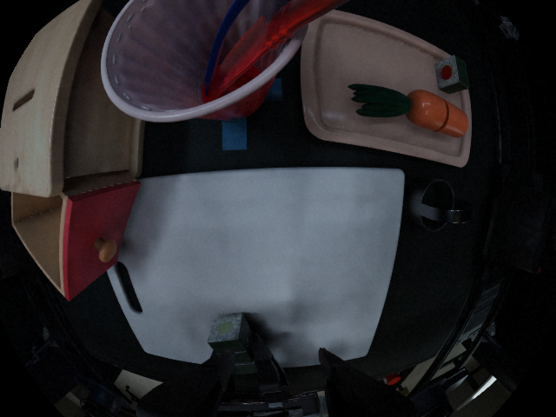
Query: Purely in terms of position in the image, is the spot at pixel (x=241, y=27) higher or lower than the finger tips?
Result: higher
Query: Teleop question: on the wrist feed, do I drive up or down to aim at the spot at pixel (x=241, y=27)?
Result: up
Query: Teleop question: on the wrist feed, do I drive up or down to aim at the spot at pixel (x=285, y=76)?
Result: up
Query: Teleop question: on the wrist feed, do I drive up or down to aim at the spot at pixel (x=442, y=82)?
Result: up
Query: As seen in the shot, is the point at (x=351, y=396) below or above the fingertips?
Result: below
